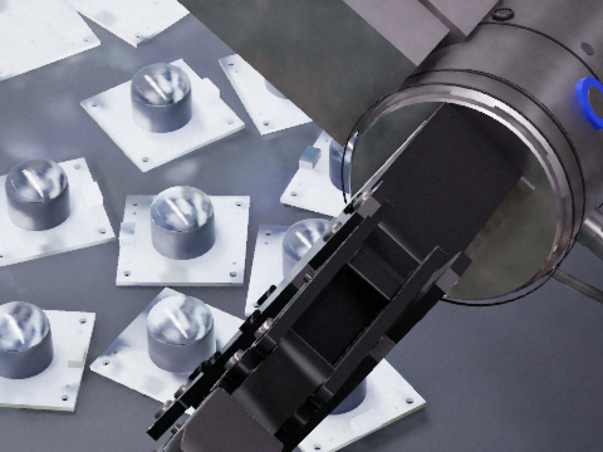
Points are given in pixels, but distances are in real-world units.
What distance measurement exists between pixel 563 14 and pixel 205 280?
23.9 centimetres

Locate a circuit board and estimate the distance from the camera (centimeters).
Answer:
(33, 342), 86.9 centimeters

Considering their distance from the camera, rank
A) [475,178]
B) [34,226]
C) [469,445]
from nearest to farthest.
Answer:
1. [475,178]
2. [469,445]
3. [34,226]

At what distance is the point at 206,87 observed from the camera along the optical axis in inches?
38.43

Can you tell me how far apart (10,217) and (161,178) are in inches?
2.12

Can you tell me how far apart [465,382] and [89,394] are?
4.60 inches

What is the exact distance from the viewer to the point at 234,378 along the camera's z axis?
1.851 ft

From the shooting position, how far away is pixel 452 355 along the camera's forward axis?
0.884m

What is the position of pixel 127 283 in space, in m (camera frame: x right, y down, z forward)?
(-0.056, 0.018, 0.909)

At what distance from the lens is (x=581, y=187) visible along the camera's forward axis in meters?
0.671

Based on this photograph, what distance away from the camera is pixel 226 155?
95.7 centimetres

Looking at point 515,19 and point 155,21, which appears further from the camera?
point 155,21

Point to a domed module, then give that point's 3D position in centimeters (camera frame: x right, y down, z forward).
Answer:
[186, 242], at (-3.7, 0.5, 91.0)

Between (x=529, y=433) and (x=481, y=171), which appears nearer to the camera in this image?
(x=481, y=171)

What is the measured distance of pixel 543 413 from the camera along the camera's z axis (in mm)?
864

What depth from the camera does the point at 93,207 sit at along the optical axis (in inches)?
36.87

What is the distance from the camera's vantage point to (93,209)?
36.85 inches

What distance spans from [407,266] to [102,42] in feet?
1.368

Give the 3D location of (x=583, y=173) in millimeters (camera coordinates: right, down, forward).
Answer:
(67, -12, 672)
